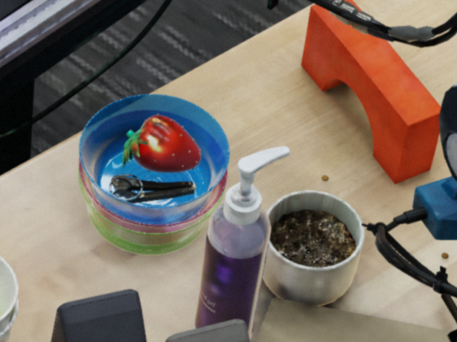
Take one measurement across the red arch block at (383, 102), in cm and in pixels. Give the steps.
Actual size: about 16.5 cm
Endpoints: (310, 9), (431, 163)
Apparent size = sqrt((431 - 310)^2 + (163 - 9)^2) = 196 px
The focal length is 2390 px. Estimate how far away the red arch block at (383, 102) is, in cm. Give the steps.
Depth = focal length * actual size / apparent size = 2390 * 16.5 / 196 = 201.2 cm
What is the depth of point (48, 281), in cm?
190.5
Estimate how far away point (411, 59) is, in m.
2.077
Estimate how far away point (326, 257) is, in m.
1.891
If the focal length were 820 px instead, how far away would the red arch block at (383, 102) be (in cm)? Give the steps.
Depth = focal length * actual size / apparent size = 820 * 16.5 / 196 = 69.0 cm
